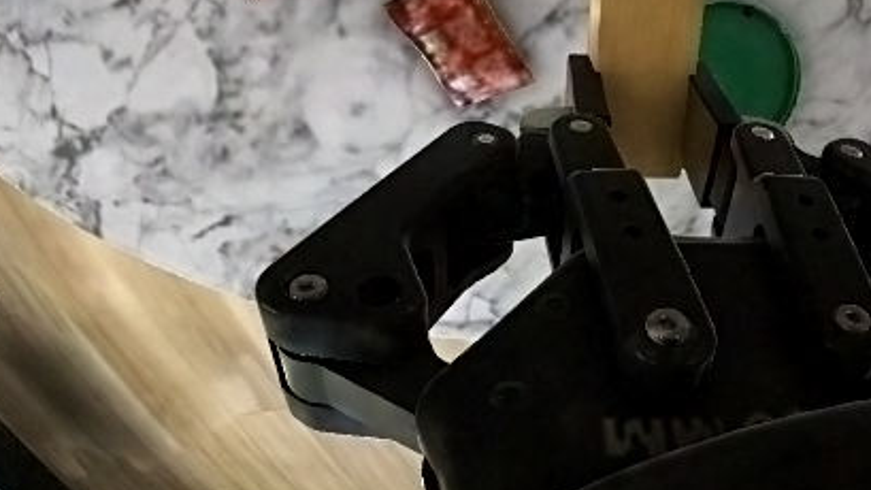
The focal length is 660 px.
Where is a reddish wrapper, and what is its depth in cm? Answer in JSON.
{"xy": [437, 5], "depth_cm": 27.0}
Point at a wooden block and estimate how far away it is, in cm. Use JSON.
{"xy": [663, 39], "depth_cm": 15.1}
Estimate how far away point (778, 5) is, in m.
0.28
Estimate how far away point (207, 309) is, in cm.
132.2
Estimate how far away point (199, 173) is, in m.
0.31
